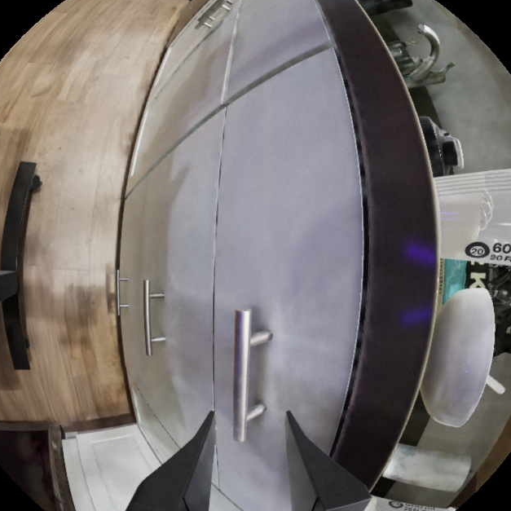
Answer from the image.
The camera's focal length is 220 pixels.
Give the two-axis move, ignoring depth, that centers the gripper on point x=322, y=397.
Right by 5.3 cm / up by 0.1 cm.

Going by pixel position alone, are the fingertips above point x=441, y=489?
Yes.

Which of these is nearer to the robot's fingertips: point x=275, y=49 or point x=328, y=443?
Point x=328, y=443.

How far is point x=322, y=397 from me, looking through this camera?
Around 13.7 cm.

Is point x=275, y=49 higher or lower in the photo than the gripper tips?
Higher.

